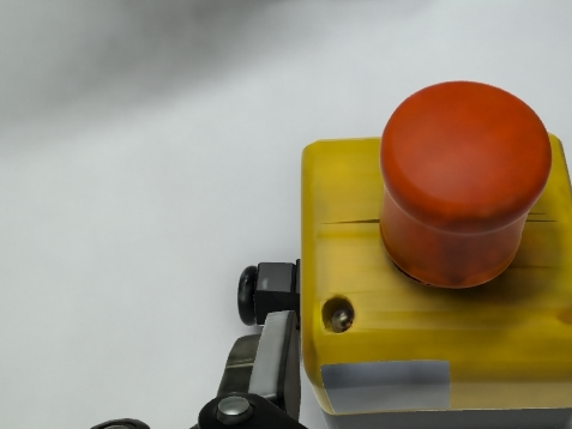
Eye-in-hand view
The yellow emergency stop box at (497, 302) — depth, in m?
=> Around 0.163 metres.
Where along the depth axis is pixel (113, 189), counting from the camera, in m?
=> Estimated at 0.264 metres.
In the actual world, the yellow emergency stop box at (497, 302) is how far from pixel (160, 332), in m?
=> Around 0.118 metres, point to point.
